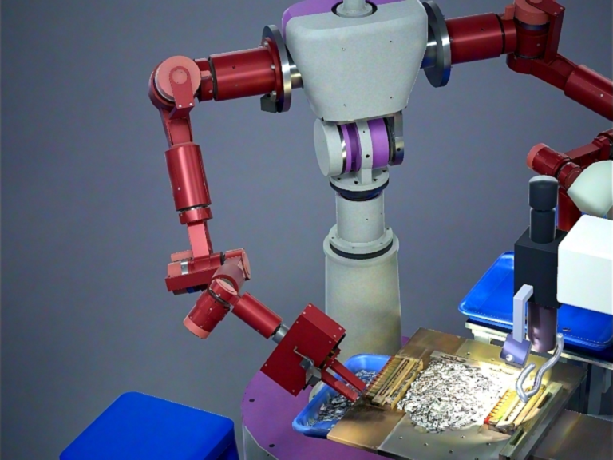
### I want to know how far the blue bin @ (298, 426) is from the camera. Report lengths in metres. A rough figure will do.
Roughly 3.7 m

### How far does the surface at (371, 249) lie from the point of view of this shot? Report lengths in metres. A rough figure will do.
Roughly 4.2 m

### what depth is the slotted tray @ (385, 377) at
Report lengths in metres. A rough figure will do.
Roughly 3.7 m

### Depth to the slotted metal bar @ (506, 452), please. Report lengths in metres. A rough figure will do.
Roughly 3.5 m

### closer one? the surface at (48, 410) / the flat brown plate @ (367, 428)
The flat brown plate @ (367, 428)

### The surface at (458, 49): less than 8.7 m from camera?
Yes

